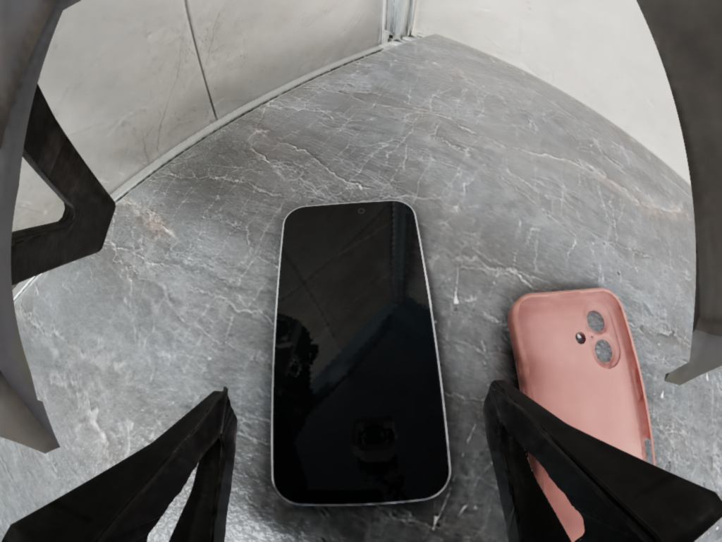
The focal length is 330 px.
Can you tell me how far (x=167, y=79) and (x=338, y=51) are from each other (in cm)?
22.5

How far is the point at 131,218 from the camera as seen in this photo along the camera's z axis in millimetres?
188

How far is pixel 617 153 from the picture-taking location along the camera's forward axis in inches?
9.23

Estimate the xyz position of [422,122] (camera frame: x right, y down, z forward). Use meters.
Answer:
(0.047, -0.113, 0.235)

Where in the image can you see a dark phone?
(378, 389)

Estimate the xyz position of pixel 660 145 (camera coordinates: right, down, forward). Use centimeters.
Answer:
(33.5, -14.0, 24.8)

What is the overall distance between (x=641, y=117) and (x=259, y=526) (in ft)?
1.541

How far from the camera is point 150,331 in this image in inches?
5.89

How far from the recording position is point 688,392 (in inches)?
5.01

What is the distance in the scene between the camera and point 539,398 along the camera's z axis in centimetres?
13.3

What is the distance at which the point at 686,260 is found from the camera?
0.578 ft

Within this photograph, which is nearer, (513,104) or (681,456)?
(681,456)

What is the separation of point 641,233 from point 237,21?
0.396 metres

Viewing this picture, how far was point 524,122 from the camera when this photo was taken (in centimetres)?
24.4

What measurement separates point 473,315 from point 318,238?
87 mm

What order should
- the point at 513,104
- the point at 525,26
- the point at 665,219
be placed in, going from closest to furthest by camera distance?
the point at 665,219, the point at 513,104, the point at 525,26

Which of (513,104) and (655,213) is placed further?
(513,104)

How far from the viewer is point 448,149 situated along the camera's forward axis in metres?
0.219
